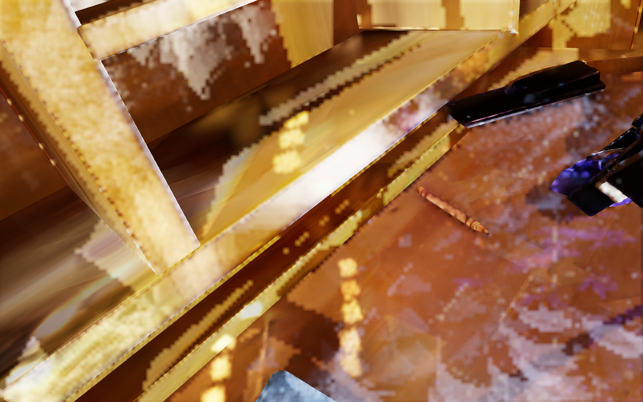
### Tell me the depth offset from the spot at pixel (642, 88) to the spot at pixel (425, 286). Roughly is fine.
-16 cm

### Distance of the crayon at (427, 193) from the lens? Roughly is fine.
40 cm

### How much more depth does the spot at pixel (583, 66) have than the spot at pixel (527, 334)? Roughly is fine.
22 cm

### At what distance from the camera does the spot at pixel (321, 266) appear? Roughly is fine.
36 cm

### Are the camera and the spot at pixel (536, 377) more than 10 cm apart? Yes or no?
yes

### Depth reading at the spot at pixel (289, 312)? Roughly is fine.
33 cm

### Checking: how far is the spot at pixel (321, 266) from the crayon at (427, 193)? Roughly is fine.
13 cm

